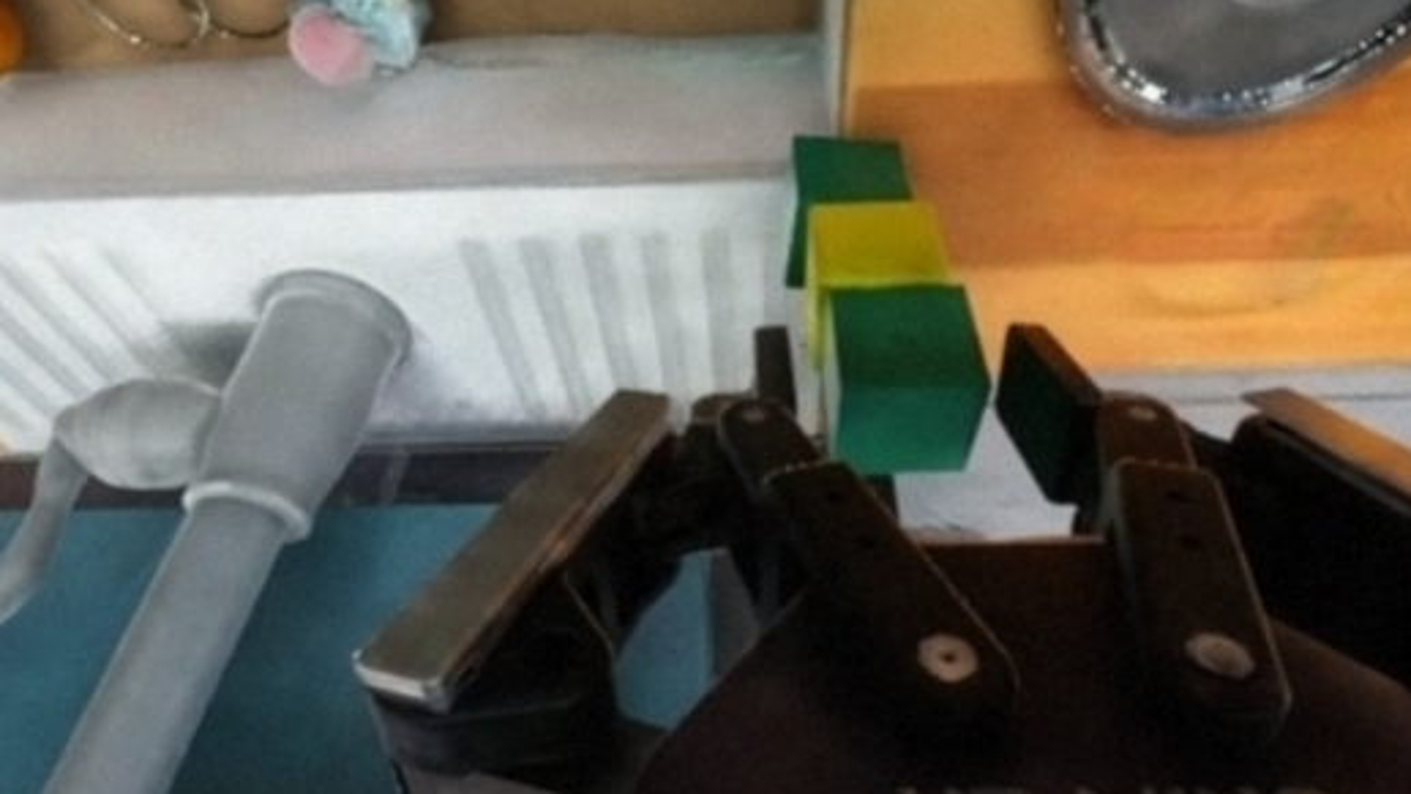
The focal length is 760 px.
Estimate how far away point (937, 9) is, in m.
0.177
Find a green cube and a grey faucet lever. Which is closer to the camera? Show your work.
Green cube: at (926, 336), depth ≈ 15.4 cm
Grey faucet lever: at (148, 424), depth ≈ 20.9 cm
Compare the depths: 15.4 < 20.9
Answer: green cube
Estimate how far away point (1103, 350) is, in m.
0.266
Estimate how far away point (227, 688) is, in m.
0.205
